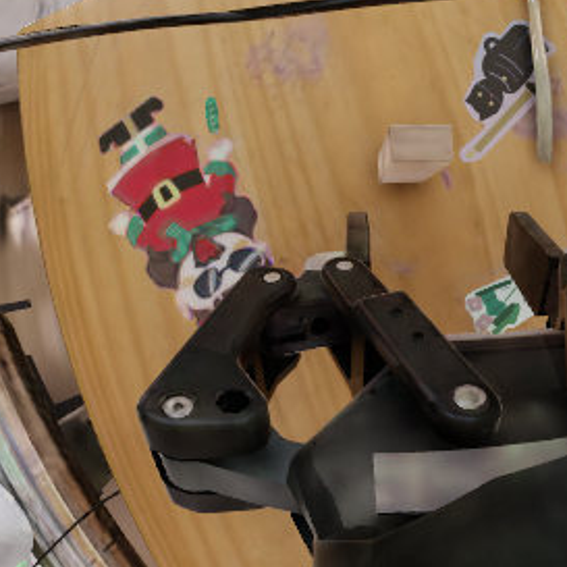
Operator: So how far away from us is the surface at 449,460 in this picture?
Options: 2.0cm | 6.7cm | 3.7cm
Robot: 6.7cm
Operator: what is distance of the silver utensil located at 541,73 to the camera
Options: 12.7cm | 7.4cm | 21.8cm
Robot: 21.8cm
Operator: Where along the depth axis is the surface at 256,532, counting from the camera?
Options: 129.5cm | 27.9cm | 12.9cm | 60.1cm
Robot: 27.9cm
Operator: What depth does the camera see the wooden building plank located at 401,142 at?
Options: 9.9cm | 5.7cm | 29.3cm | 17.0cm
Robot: 17.0cm
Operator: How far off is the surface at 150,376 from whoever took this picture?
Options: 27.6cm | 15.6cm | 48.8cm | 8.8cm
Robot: 27.6cm
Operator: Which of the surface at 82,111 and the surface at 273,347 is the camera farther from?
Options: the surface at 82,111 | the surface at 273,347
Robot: the surface at 82,111
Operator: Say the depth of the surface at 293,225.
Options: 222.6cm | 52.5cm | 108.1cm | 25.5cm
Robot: 25.5cm
